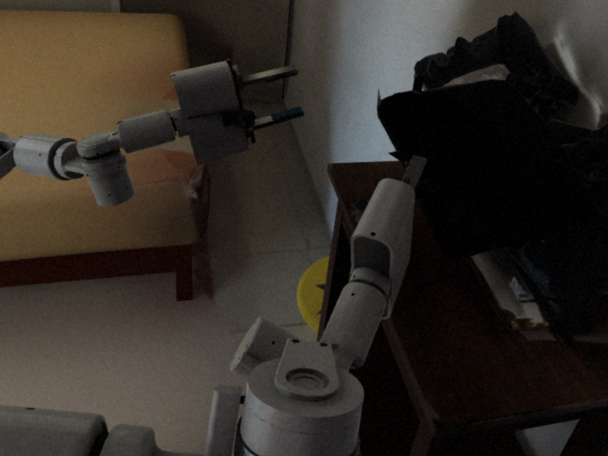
The point at 512,80 has a depth from the camera of 107.4 centimetres.
Relative to the camera, the point at 399,437 is deeper than the point at 385,328 by 24.1 centimetres.
From where the picture was taken, the point at 218,80 is about 97.4 centimetres away.
The point at 467,63 lies at roughly 109.4 centimetres from the camera.
Measured from the camera, the closer of the point at 502,284 and the point at 316,352 is the point at 316,352.
The actual distance between the point at 512,80 and the point at 316,352 is close to 83.1 centimetres.
The point at 385,328 and the point at 467,63 sit about 47.9 centimetres from each other.
